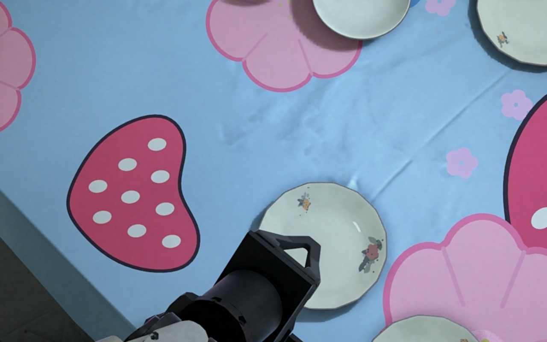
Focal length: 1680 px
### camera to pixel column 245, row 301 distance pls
Around 127 centimetres.

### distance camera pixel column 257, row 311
Around 127 centimetres.

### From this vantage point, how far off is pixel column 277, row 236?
Around 135 centimetres.

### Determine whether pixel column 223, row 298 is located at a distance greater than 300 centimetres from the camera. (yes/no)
No.

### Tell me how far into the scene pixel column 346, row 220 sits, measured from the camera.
Around 148 centimetres.

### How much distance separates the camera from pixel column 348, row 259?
Around 147 centimetres.

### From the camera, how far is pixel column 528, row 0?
Around 154 centimetres.

